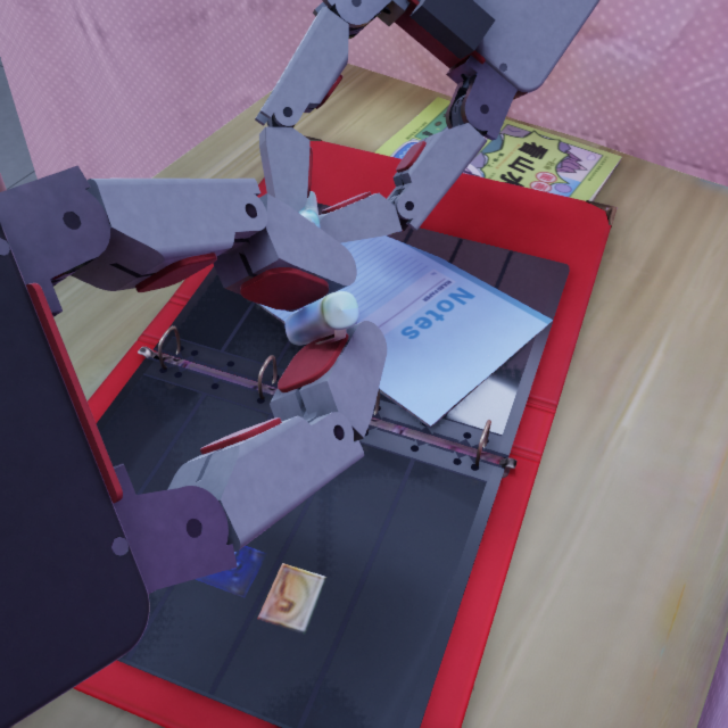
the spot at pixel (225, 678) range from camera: 18.5 in
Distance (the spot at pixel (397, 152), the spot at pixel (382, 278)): 7.9 in
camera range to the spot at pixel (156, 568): 9.6 in
